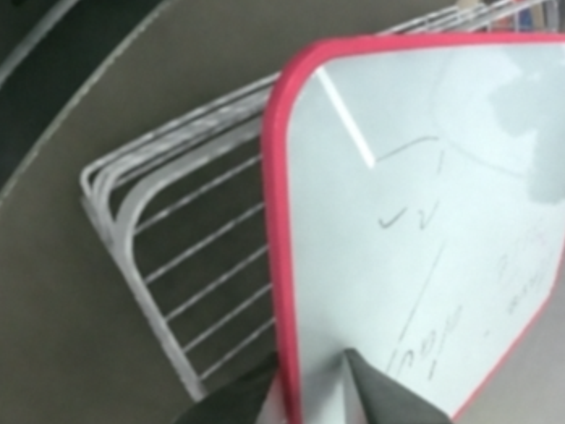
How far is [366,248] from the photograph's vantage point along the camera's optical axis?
0.176m

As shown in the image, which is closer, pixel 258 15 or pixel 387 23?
pixel 258 15

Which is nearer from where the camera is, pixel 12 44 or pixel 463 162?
pixel 12 44

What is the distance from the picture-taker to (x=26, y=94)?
8.98 inches

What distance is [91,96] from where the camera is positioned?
0.233 metres

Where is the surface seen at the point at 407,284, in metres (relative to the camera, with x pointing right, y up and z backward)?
(0.056, -0.032, -0.209)

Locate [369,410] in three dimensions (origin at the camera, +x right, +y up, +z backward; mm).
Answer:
(23, -54, -120)

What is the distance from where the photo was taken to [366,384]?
142 mm

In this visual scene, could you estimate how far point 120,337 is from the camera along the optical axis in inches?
11.03

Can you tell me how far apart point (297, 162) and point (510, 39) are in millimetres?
155

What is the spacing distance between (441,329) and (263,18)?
223mm

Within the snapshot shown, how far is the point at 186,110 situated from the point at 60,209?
0.304ft

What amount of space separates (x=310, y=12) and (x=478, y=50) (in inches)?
6.12

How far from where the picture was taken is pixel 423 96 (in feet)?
0.571

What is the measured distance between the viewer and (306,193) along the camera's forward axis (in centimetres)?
14.4

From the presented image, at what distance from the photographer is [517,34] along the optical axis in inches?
8.61

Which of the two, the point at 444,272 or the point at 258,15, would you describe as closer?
the point at 444,272

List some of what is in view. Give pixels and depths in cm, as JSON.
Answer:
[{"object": "white wire dish rack", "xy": [118, 238], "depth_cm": 14.2}, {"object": "whiteboard", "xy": [426, 143], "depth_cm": 18.5}]
